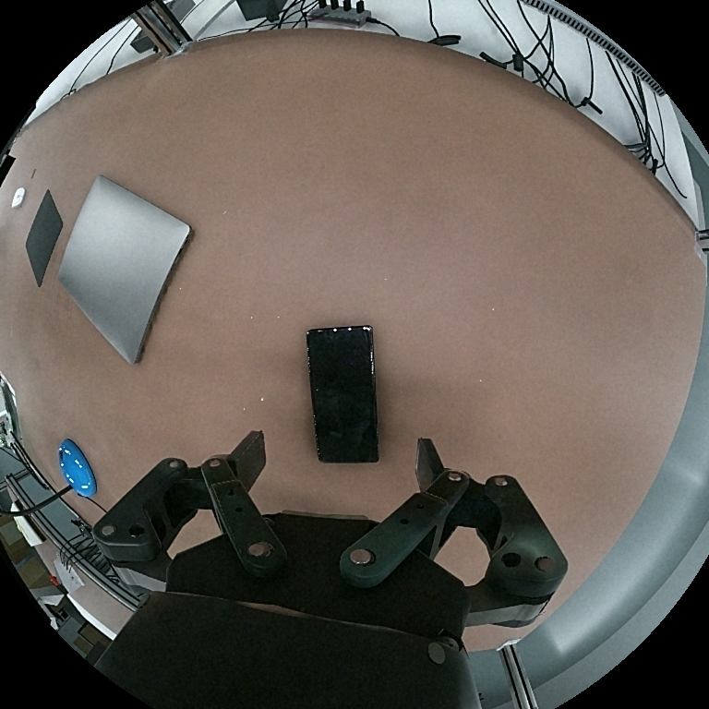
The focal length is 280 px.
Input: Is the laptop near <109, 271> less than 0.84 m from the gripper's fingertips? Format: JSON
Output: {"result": true}
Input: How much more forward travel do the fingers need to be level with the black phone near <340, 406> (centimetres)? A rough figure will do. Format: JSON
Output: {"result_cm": 14}
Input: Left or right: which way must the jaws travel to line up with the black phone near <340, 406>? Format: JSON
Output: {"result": "left"}
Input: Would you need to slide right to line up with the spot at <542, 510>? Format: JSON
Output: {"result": true}
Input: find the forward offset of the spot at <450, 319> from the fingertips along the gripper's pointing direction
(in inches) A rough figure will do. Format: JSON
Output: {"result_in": 6}
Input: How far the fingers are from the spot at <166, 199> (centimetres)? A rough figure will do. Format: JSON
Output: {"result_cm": 40}
